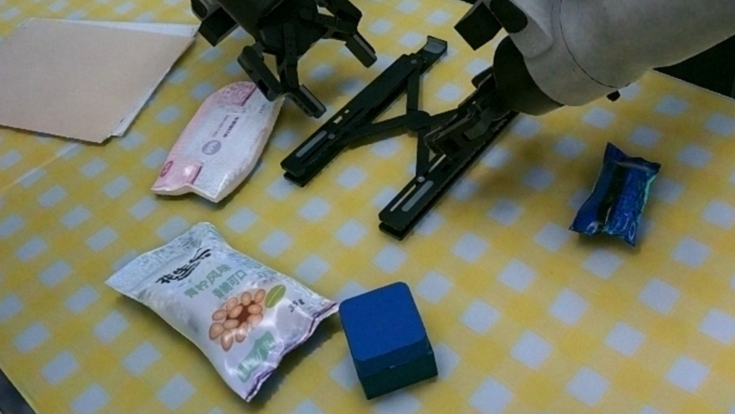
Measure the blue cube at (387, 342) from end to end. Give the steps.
Actual span ≈ 8.2 cm
Edges: (369, 291), (403, 386)
Span in the image = sqrt((403 - 369)^2 + (386 - 291)^2) = 101 px
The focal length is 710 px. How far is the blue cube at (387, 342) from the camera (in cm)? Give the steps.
Depth = focal length * actual span / span in the image = 710 * 8.2 / 101 = 57.6 cm
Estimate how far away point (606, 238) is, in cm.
65.2
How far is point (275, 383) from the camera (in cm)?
60.2
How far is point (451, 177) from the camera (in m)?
0.709
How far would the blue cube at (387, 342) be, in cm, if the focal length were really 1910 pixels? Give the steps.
Depth = focal length * actual span / span in the image = 1910 * 8.2 / 101 = 155.1 cm
